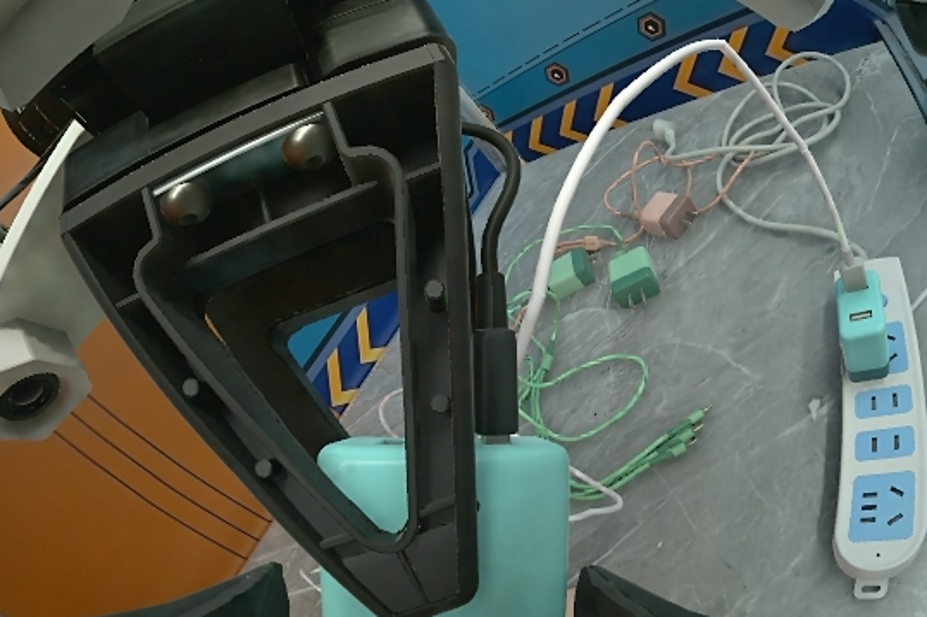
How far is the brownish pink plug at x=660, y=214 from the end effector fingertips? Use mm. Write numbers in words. four hundred thirteen millimetres
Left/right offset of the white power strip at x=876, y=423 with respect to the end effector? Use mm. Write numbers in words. right by two hundred twenty-one millimetres
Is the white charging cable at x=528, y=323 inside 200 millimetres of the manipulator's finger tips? yes
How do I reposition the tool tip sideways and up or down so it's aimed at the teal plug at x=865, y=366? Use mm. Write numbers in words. right by two hundred sixteen millimetres, up by fifteen millimetres
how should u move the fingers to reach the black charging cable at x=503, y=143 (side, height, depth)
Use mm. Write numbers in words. right by sixteen millimetres, up by ninety millimetres, forward by twenty-three millimetres
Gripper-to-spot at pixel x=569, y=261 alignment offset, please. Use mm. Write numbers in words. right by one hundred thirty-two millimetres, up by sixty-five millimetres
